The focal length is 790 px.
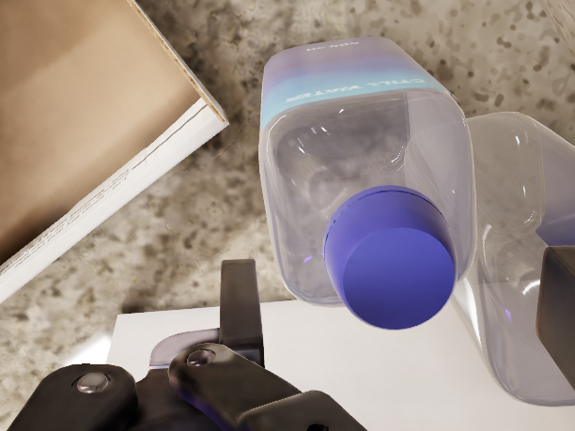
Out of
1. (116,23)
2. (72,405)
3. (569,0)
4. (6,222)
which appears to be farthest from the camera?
(6,222)

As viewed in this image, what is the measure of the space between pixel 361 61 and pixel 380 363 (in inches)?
4.99

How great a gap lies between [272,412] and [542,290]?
9.0 centimetres

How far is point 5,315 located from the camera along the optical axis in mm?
371

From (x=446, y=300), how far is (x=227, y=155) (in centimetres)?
18.9

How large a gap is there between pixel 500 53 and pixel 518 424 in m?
0.158

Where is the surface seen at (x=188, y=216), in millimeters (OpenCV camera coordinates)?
(-45, 1, 360)

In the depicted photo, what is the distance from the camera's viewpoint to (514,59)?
346 mm

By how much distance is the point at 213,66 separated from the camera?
340mm

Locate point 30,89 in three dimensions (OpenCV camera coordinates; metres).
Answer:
(-0.107, -0.052, 0.335)

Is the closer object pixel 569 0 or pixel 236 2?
pixel 569 0

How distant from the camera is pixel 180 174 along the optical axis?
1.162 feet

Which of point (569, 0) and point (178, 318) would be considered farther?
point (178, 318)

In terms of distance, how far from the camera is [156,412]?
0.378 ft

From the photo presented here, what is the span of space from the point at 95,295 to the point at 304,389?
4.62 inches

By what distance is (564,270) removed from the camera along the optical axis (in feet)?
0.512

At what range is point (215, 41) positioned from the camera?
33.7cm

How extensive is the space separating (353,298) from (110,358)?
18.6cm

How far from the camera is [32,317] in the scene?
0.372 m

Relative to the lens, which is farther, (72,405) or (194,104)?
(194,104)

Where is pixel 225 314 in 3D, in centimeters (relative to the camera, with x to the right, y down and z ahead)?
(-1.1, 1.7, 13.9)

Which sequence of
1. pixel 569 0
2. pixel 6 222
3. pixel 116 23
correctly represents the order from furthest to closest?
pixel 6 222, pixel 116 23, pixel 569 0

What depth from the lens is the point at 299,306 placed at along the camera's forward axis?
0.368m
